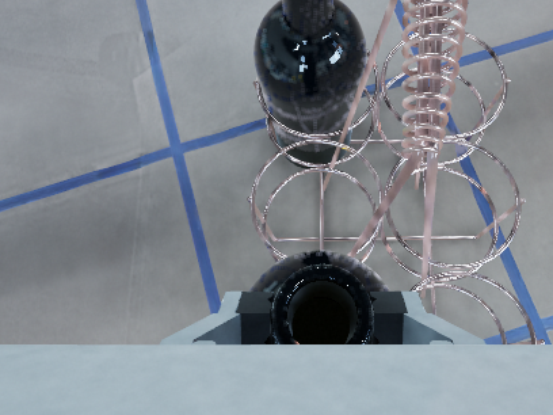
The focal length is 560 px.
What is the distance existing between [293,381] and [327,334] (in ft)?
0.890

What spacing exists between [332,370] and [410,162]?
7.6cm

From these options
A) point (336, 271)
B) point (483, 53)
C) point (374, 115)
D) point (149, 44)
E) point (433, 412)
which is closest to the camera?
point (433, 412)

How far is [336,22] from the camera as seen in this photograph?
31.4 centimetres

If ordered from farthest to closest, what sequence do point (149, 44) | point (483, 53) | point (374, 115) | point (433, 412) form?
point (149, 44) → point (483, 53) → point (374, 115) → point (433, 412)

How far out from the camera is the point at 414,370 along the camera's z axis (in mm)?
114

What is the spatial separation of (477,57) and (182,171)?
0.291 meters

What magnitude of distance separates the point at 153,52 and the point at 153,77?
28mm

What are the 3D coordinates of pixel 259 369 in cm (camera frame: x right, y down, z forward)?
(-0.3, 3.2, 11.6)

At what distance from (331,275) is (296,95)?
20.6cm

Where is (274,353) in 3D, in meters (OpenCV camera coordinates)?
(0.000, 0.030, 0.122)

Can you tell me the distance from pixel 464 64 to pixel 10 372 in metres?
0.476

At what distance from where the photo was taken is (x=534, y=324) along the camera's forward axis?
43.9cm

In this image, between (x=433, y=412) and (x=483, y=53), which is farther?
(x=483, y=53)

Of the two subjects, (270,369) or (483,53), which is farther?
(483,53)

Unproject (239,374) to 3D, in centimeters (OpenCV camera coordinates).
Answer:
(-0.7, 3.3, 11.5)

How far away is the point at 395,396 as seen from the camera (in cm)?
10.7

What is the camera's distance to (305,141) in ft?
1.238

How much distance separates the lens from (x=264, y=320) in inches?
6.33

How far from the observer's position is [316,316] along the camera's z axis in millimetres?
385

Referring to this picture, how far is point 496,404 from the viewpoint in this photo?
0.339 feet

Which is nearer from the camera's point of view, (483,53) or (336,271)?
(336,271)

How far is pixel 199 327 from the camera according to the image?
15.2cm
